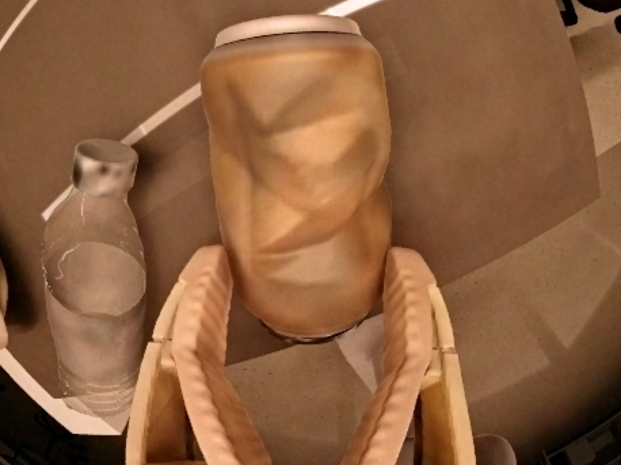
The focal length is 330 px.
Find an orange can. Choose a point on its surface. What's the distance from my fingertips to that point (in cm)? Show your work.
Where the fingertips would meet: at (306, 254), depth ≈ 13.2 cm
Orange can: at (308, 259), depth ≈ 10.8 cm
Forward = object depth − fingertip depth = 10.8 − 13.2 = -2.4 cm
Right of the fingertips ≈ 0.2 cm
Down from the fingertips ≈ -0.2 cm
Distance = √(forward² + right² + down²) = √((-2.4)² + 0.2² + (-0.2)²) = 2.4 cm
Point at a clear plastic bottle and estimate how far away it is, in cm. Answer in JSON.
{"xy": [82, 260], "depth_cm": 11.3}
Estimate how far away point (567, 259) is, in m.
1.21
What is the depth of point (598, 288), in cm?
128.9
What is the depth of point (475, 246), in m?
0.18
